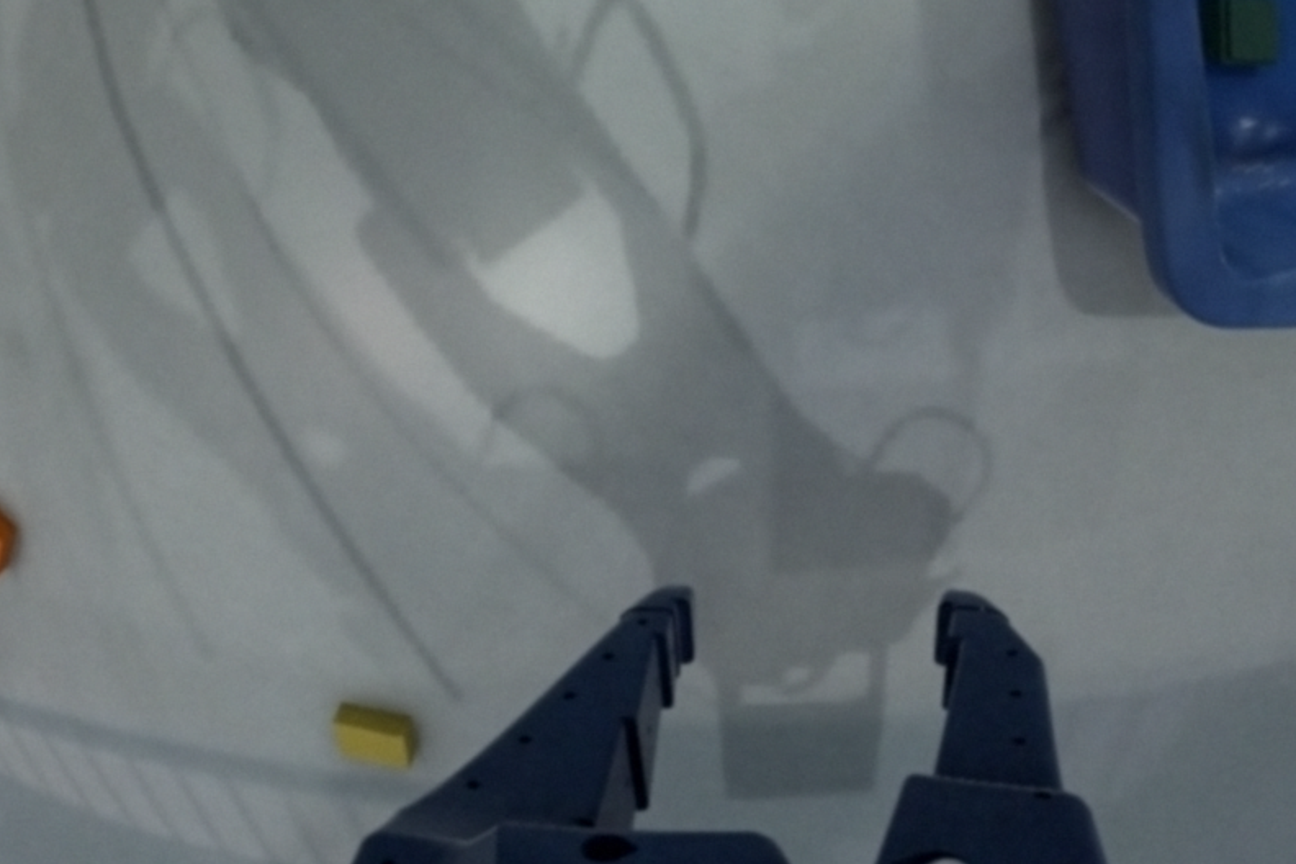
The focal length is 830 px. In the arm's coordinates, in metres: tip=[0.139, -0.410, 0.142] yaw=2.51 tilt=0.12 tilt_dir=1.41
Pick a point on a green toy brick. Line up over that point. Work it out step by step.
Green toy brick: at (1226, 35)
Where the gripper would land: (761, 423)
Gap right in the image ~ 0.099 m
Gap up in the image ~ 0.095 m
Image right, in the arm's axes = (cos(yaw), sin(yaw)) = (cos(2.51), sin(2.51)) = (-0.807, 0.590)
Image up, in the arm's axes = (-sin(yaw), cos(yaw)) = (-0.590, -0.807)
Move = gap right * image right + gap up * image up = 0.099 * (-0.807, 0.590) + 0.095 * (-0.590, -0.807) = (-0.136, -0.018) m
Goal = tip + move = (0.139, -0.410) + (-0.136, -0.018) = (0.003, -0.428) m
Length of the move = sqrt((-0.136)**2 + (-0.018)**2) = 0.137 m
Lined up to begin with (within 0.02 m)? 0.137 >= 0.02, so no
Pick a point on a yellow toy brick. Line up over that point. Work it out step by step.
Yellow toy brick: at (382, 738)
Where the gripper would land: (761, 423)
Gap right in the image ~ -0.117 m
Gap up in the image ~ -0.101 m
Image right, in the arm's axes = (cos(yaw), sin(yaw)) = (cos(2.51), sin(2.51)) = (-0.807, 0.590)
Image up, in the arm's axes = (-sin(yaw), cos(yaw)) = (-0.590, -0.807)
Move = gap right * image right + gap up * image up = -0.117 * (-0.807, 0.590) + (-0.101) * (-0.590, -0.807) = (0.154, 0.012) m
Goal = tip + move = (0.139, -0.410) + (0.154, 0.012) = (0.293, -0.398) m
Length of the move = sqrt(0.154**2 + 0.012**2) = 0.154 m
Lined up to begin with (within 0.02 m)? 0.154 >= 0.02, so no
